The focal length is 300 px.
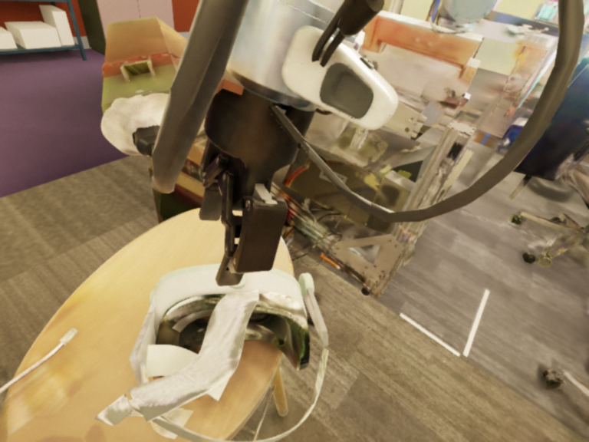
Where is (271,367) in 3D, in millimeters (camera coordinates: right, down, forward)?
(-29, 188, 388)

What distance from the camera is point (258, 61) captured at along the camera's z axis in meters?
0.17

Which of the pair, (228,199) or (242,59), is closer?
(242,59)

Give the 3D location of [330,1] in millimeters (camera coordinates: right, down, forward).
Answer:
(18, -113, 155)

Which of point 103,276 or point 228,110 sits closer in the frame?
point 228,110

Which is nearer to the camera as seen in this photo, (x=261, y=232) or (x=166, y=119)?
(x=166, y=119)

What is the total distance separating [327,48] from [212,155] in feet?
0.61

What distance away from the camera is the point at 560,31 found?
0.243 ft

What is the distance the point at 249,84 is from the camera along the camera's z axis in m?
0.19

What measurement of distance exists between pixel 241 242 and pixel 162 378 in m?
0.14

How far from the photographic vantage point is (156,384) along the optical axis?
23.4cm

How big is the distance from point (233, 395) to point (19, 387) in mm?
221

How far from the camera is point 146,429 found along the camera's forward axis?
30.7 cm

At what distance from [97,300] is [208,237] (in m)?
0.18

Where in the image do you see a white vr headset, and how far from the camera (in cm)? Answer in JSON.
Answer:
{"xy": [247, 305], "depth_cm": 32.1}

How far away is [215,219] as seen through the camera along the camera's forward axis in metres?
0.33

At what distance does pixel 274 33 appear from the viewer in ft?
0.53

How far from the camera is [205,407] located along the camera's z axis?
13.24 inches
